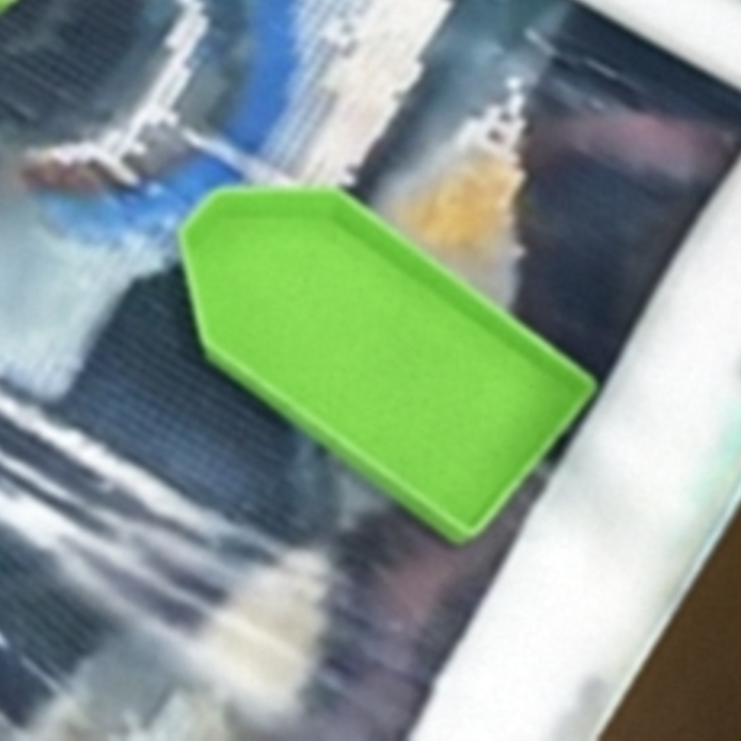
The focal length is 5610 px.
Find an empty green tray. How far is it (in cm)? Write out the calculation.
Pixel: (271, 258)
Endpoints: (192, 212), (532, 466)
Size in the image = √((532 - 192)² + (466 - 212)²) = 424 px
Actual size ≈ 9.0 cm
Depth = focal length × actual size / size in the image = 5610 × 9.0 / 424 = 119.1 cm
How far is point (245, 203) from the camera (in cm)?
122.3
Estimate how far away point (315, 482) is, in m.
1.195
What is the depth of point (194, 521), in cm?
118.8
